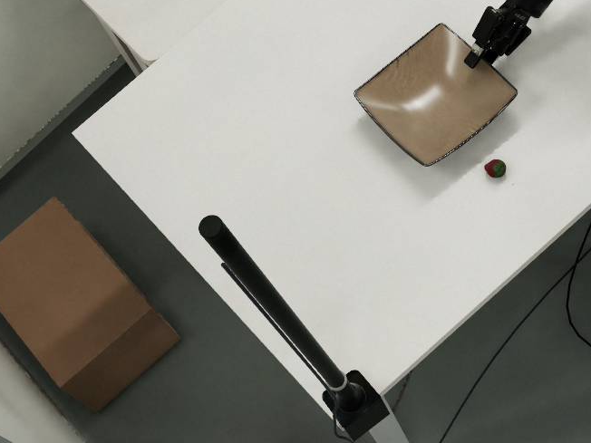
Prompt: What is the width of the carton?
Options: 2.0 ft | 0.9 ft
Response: 0.9 ft

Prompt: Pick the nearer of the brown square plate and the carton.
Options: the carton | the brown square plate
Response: the brown square plate

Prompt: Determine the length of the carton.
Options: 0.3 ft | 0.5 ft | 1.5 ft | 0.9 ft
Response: 1.5 ft

